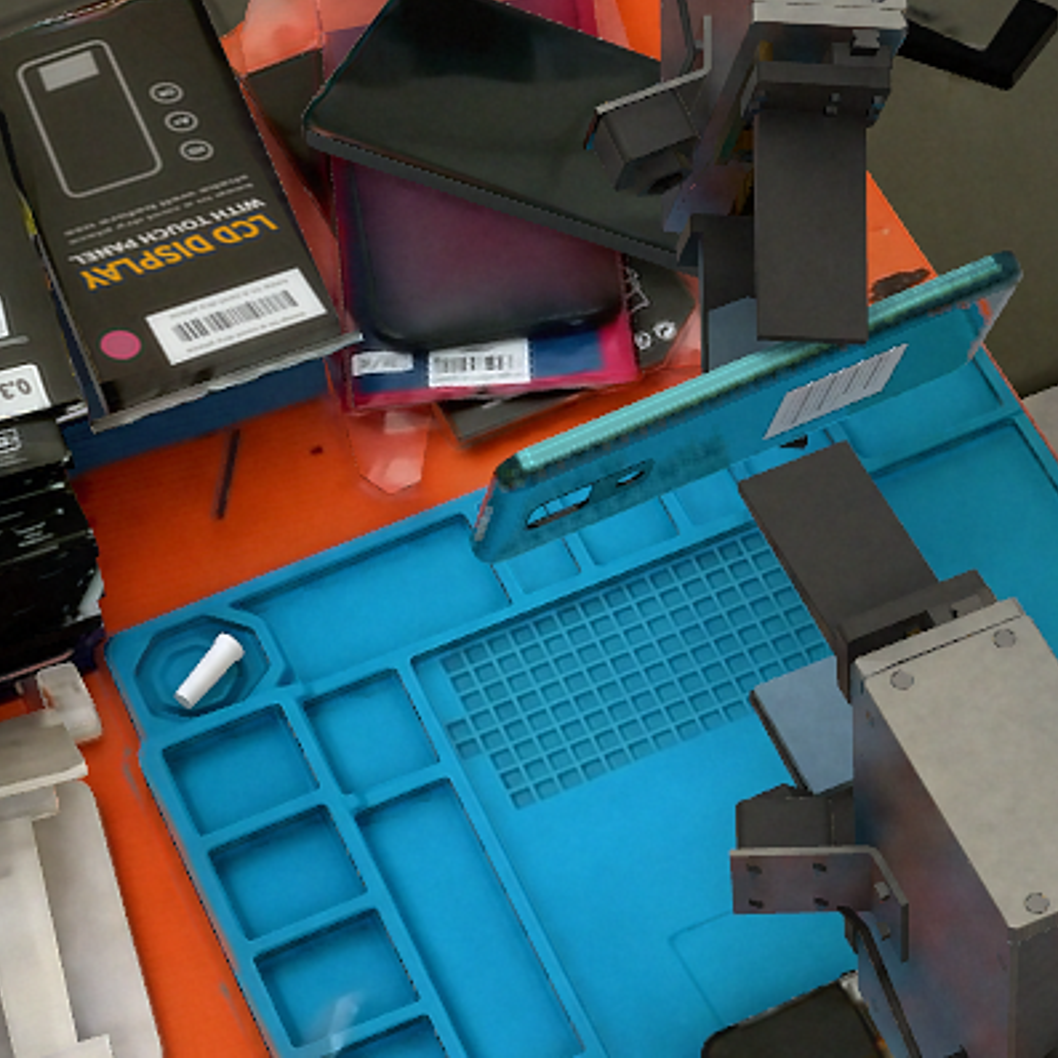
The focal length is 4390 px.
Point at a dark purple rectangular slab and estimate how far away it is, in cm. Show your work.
Location: (435, 326)
Edge pixels: (341, 282), (626, 254)
Span in pixels = √((626 - 341)² + (282 - 254)²) = 286 px
Real span ≈ 9.5 cm
Distance = focal length · real span / span in pixels = 4390 · 9.5 / 286 = 145.8 cm
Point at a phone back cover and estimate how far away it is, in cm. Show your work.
Location: (755, 406)
Edge pixels: (477, 520), (1012, 295)
Span in pixels = √((1012 - 477)² + (520 - 295)²) = 580 px
Real span ≈ 16.5 cm
Distance = focal length · real span / span in pixels = 4390 · 16.5 / 580 = 124.9 cm
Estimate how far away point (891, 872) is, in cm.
106.7
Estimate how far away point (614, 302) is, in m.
1.45
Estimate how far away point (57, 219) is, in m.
1.43
